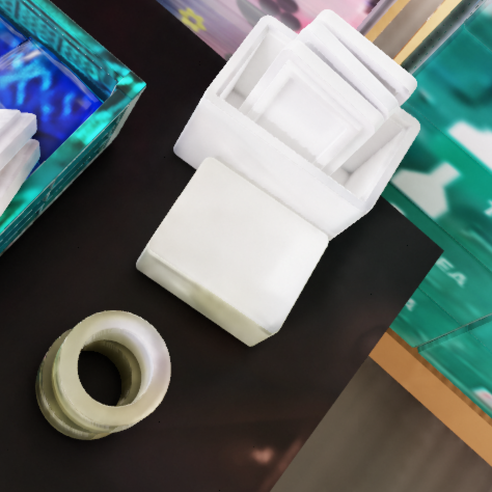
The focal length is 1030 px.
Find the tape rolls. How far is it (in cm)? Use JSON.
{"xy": [72, 430], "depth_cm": 107.3}
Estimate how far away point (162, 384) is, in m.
1.038
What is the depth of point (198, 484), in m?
1.125
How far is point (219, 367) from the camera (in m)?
1.182
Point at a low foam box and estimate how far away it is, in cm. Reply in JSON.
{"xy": [276, 252], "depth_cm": 116.1}
